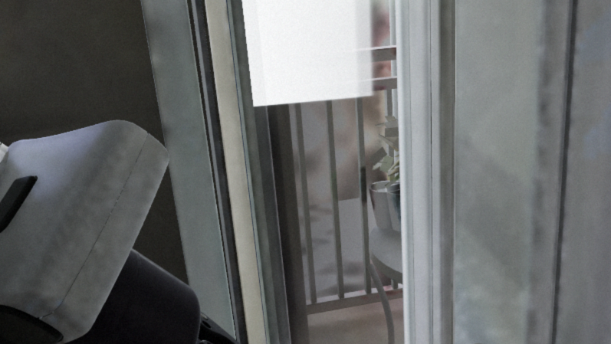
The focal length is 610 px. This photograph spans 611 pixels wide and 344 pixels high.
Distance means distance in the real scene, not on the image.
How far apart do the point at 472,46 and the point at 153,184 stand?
114mm

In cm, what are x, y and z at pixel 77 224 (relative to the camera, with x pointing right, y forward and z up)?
(-5.8, 15.4, -1.4)

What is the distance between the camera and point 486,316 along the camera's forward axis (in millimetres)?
221

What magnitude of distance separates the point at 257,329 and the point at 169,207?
54.6cm

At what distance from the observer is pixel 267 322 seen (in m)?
1.13

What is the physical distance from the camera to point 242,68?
38.88 inches

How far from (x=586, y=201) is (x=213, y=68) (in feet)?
3.70

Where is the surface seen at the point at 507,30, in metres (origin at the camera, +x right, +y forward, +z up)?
(0.060, 0.182, 0.042)

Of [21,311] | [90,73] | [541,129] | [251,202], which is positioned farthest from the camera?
[90,73]

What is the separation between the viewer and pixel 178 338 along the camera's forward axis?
219mm

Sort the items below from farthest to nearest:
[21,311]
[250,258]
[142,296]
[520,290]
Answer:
1. [250,258]
2. [142,296]
3. [520,290]
4. [21,311]

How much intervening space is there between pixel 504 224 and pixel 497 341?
0.05 m

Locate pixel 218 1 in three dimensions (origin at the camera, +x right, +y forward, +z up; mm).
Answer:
(-166, 1178, 325)

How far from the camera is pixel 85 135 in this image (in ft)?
0.60

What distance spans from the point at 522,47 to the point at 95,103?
1.61 m

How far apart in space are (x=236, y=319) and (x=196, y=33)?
0.67 m

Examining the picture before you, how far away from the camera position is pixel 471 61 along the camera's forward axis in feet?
0.68

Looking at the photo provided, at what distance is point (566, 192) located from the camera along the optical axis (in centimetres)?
18.0

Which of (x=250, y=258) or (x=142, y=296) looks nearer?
(x=142, y=296)

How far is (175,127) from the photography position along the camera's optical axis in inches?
37.85

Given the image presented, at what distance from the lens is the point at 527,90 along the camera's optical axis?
0.577ft

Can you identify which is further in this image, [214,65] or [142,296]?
[214,65]
